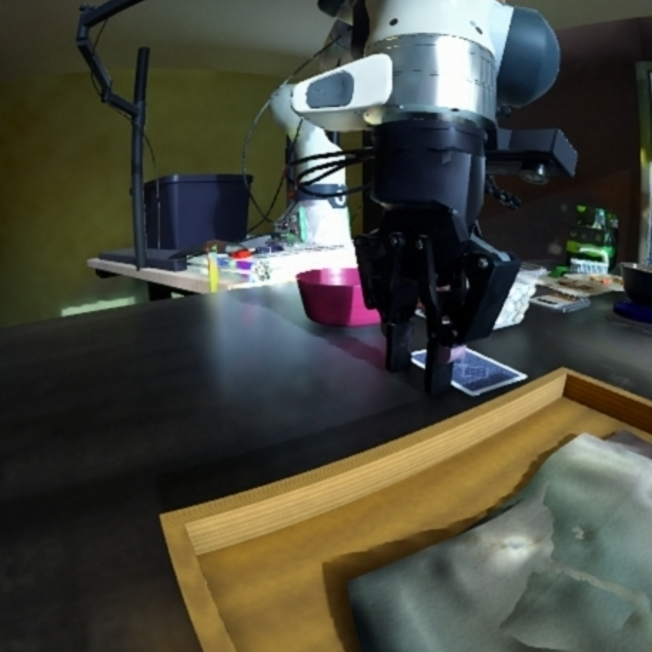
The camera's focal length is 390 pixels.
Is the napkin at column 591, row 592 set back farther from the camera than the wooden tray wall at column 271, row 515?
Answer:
No.
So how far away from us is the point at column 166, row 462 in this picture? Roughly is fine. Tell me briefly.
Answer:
The point at column 166, row 462 sits about 19 centimeters away.
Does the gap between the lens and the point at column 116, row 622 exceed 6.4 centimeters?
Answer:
Yes.
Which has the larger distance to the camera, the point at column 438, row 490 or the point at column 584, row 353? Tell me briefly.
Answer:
The point at column 584, row 353 is further away.
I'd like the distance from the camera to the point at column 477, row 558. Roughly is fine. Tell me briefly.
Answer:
11 centimeters from the camera.
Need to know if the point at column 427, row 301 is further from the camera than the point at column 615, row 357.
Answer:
No.
